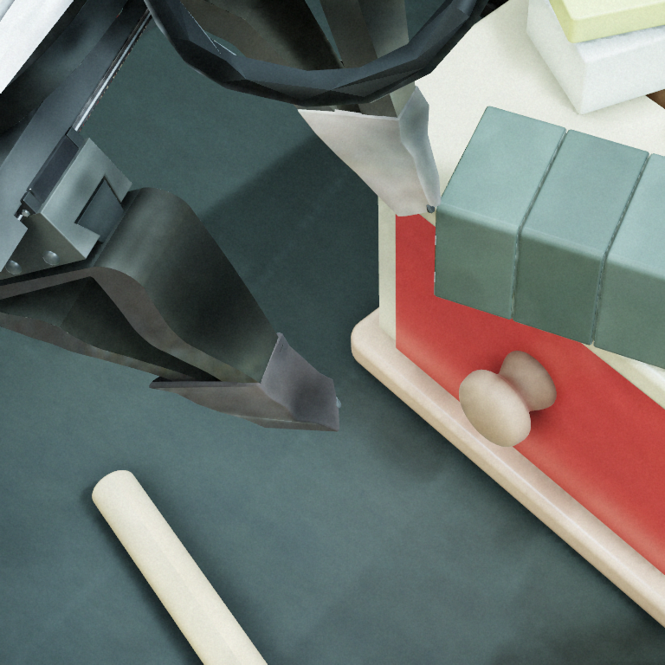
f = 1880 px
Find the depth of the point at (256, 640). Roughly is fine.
Approx. 22 inches

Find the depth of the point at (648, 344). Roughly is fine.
Approx. 18 inches

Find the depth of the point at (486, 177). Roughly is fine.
Approx. 18 inches

